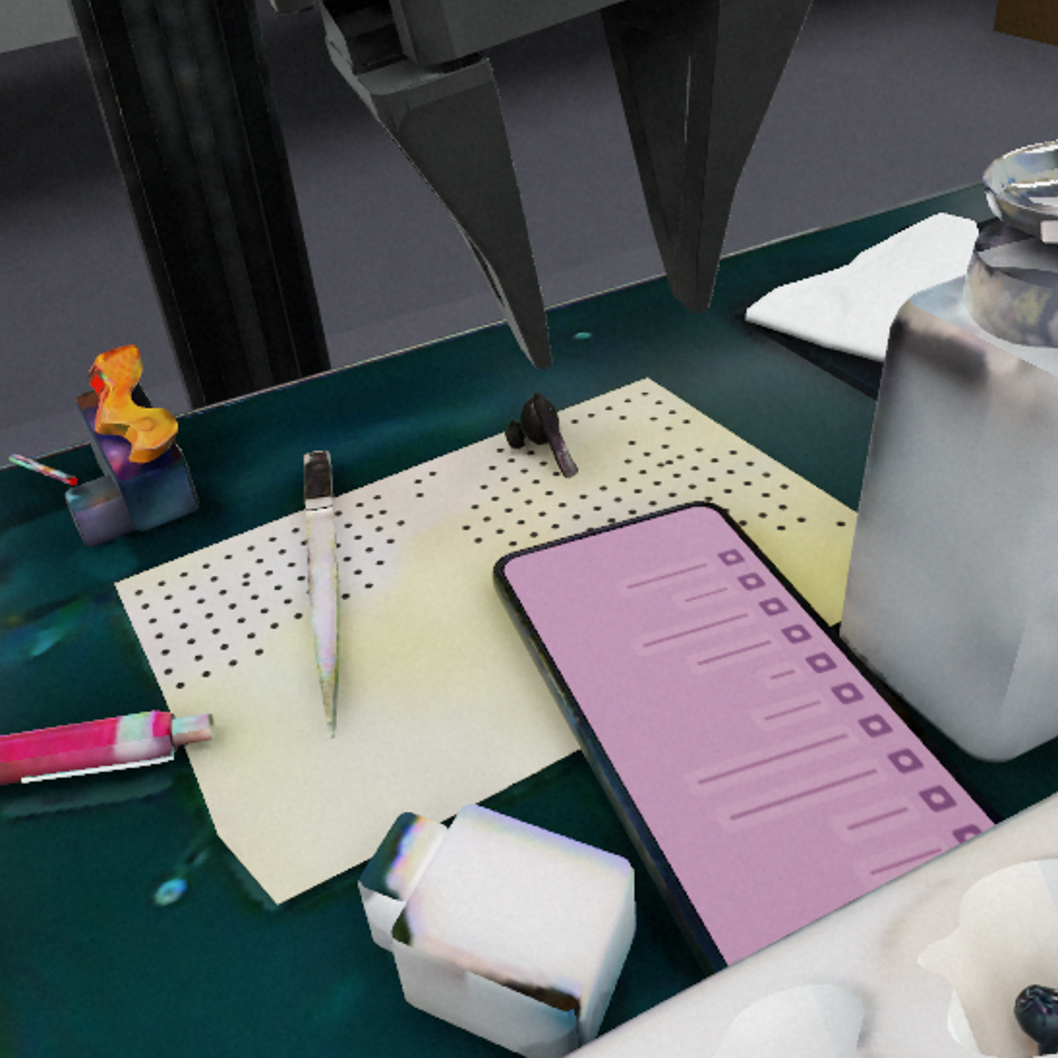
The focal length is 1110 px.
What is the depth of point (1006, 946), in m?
0.197
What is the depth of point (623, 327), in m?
0.470
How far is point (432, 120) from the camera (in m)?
0.189
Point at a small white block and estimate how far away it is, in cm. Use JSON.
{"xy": [509, 904], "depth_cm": 22.5}
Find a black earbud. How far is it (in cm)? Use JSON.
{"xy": [534, 418], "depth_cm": 38.9}
